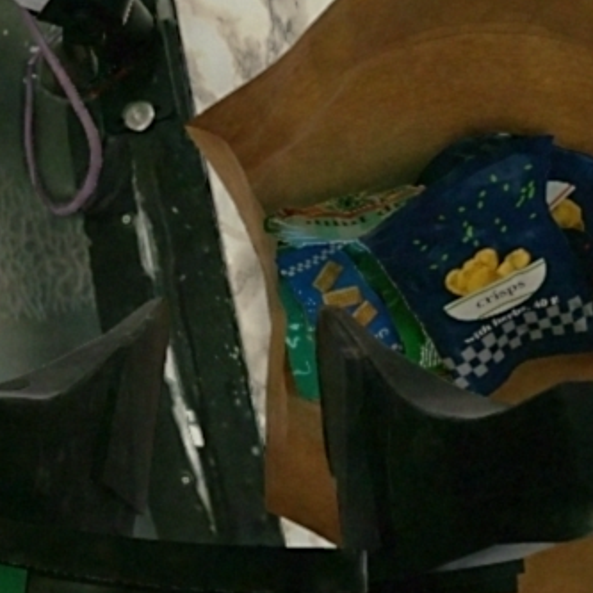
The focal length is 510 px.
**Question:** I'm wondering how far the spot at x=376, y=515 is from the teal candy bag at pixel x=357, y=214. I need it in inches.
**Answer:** 8.9in

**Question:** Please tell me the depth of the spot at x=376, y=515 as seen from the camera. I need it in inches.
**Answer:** 3.4in

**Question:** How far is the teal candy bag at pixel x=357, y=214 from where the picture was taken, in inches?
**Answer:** 11.5in

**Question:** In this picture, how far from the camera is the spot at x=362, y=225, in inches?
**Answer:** 11.0in

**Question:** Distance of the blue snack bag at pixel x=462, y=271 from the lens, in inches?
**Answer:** 12.0in

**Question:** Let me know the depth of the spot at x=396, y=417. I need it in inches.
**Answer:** 3.3in

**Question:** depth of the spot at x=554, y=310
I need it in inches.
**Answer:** 12.5in

